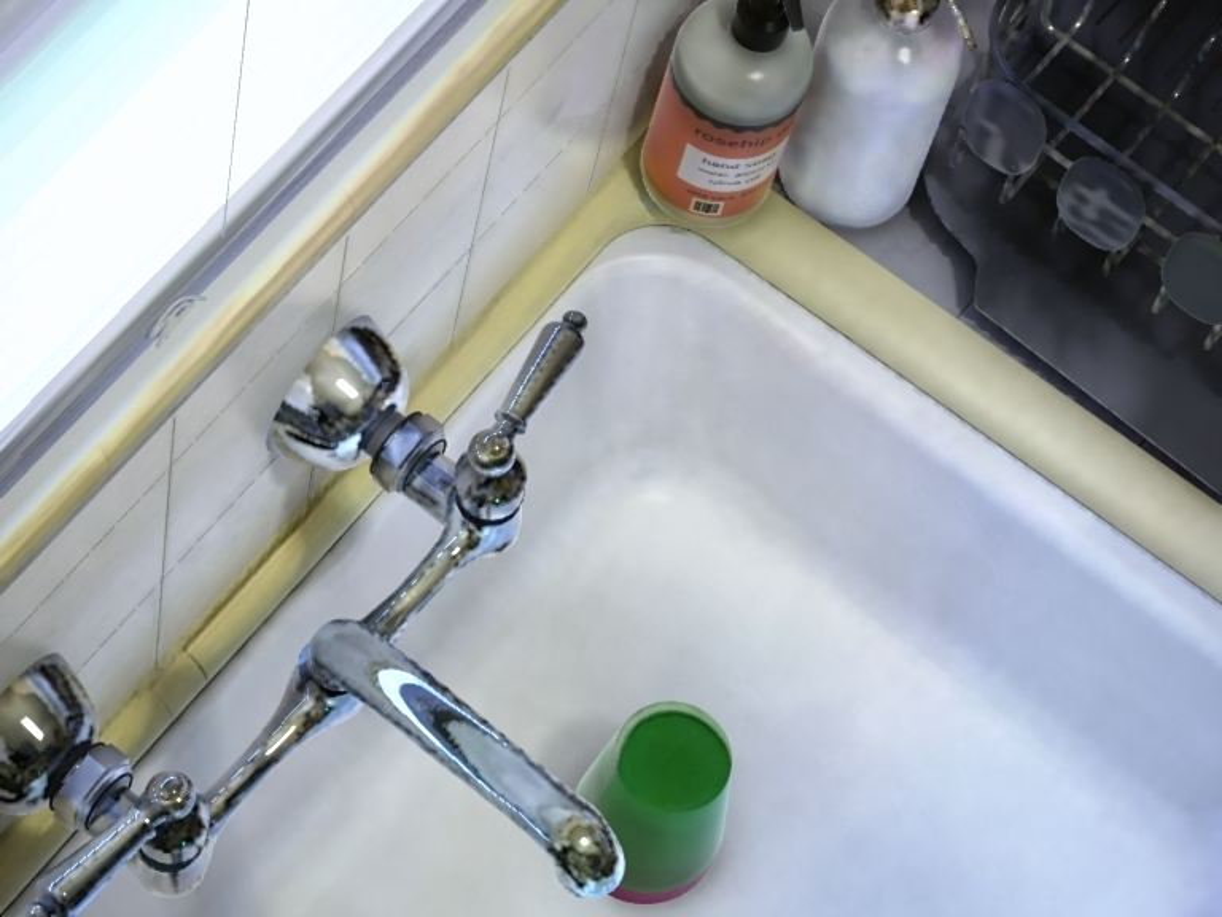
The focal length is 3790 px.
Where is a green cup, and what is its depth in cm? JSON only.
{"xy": [662, 804], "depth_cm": 180.5}
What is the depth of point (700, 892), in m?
1.896
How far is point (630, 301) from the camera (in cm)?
189.5
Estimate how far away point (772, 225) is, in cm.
186.9
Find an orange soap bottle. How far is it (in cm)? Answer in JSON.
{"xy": [715, 113], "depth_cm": 176.7}
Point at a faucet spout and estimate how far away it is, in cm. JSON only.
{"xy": [490, 776], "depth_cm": 150.7}
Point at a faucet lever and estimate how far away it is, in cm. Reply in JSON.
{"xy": [69, 885], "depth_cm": 146.4}
